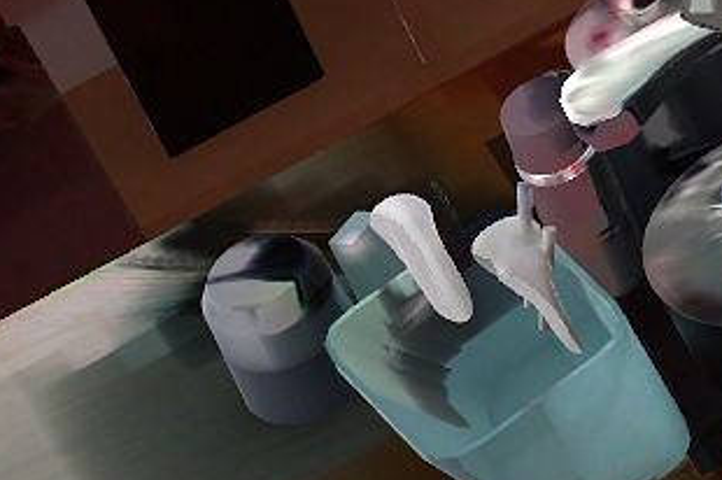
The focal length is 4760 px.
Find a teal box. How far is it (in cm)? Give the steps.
Location: (506, 322)
Edge pixels: (398, 430), (598, 284)
Size in the image = √((598 − 398)² + (430 − 284)²) = 248 px
Physical size ≈ 15.1 cm
Distance from the camera = focal length × physical size ÷ size in the image = 4760 × 15.1 ÷ 248 = 289.8 cm
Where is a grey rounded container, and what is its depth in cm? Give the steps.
Location: (273, 369)
Edge pixels: (245, 240), (328, 414)
Size in the image = √((328 − 245)² + (414 − 240)²) = 193 px
Physical size ≈ 12.3 cm
Distance from the camera = focal length × physical size ÷ size in the image = 4760 × 12.3 ÷ 193 = 303.4 cm
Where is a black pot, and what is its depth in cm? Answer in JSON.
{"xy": [718, 245], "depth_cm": 293.6}
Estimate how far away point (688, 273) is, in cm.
293.1
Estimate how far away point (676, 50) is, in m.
2.919
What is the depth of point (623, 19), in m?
3.034
